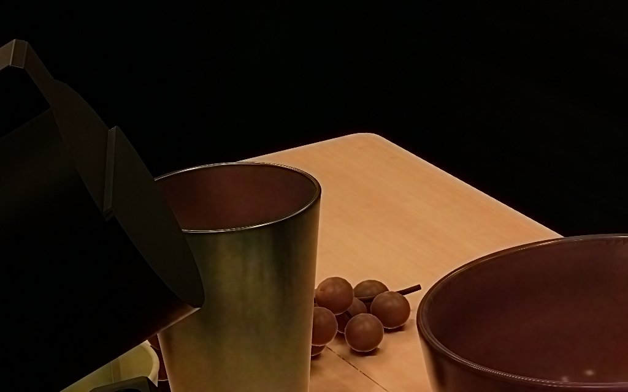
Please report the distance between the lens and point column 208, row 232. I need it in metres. The depth of point column 208, row 232 is 0.940 meters.
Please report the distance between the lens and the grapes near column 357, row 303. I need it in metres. The depth of the grapes near column 357, row 303 is 1.096 meters.
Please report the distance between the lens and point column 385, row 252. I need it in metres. The depth of point column 385, row 252 is 1.188 meters.
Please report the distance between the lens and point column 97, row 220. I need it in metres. The depth of point column 97, row 220 is 0.507 meters.
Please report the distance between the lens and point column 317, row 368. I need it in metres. The depth of point column 317, row 368 is 1.072 meters.
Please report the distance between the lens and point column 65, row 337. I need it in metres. The depth of point column 65, row 337 is 0.517 meters.
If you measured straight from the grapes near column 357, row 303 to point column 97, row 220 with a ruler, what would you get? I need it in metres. The real-world distance between the grapes near column 357, row 303 and point column 97, row 220 is approximately 0.593 meters.
